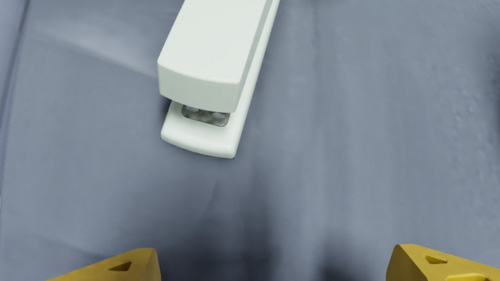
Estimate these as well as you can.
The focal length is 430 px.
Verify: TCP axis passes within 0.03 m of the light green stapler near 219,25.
Nope

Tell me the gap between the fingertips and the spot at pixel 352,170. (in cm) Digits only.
8.1

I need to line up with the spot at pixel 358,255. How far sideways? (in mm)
38 to the right

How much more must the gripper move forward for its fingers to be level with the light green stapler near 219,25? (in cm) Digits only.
6.3

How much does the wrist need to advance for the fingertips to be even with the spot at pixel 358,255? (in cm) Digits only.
4.0

